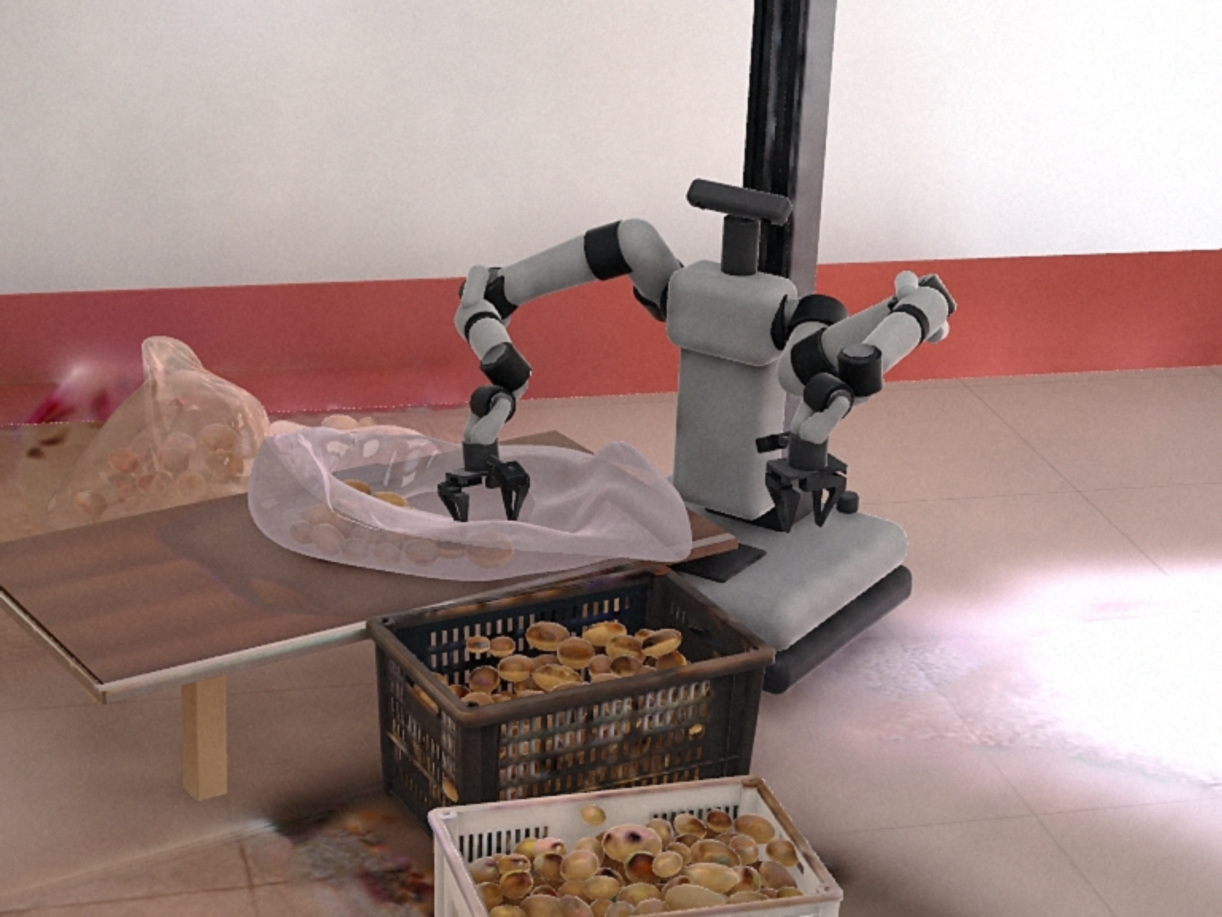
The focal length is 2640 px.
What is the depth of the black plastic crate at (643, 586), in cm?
395.7
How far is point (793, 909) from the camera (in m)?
3.274
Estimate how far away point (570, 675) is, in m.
3.956
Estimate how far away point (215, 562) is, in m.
4.120
